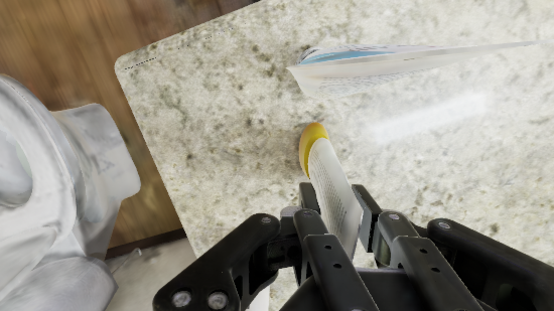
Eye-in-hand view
Q1. Which way to the point at column 515, row 238 from the tool tip, left or right?
A: right
B: left
A1. A

Q2. Robot, how far forward along the tool axis is the point at column 541, row 120 from your fingertips?
A: 2.4 centimetres
B: 4.8 centimetres
C: 9.8 centimetres
A2. C

Q3. is the point at column 443, row 13 more right than the gripper fingers
A: No
B: Yes
A3. B

Q4. Sideways move to line up with the point at column 541, row 120, please.
A: right 20.7 centimetres
B: left 20.7 centimetres
A4. A

Q5. How far forward must the end effector still travel before its fingertips come level with the point at column 443, row 13?
A: 43.5 centimetres
B: 21.1 centimetres
C: 4.9 centimetres
D: 10.2 centimetres
A5. D

Q6. What's the forward offset of the point at column 515, row 238 from the fingertips along the tool axis?
A: 14.2 centimetres
B: 6.5 centimetres
C: 21.0 centimetres
D: 9.6 centimetres
A6. D

Q7. In the gripper's own coordinates, how far up or down is the point at column 443, row 13 from its approach axis?
A: up 12.2 centimetres
B: down 12.2 centimetres
A7. A

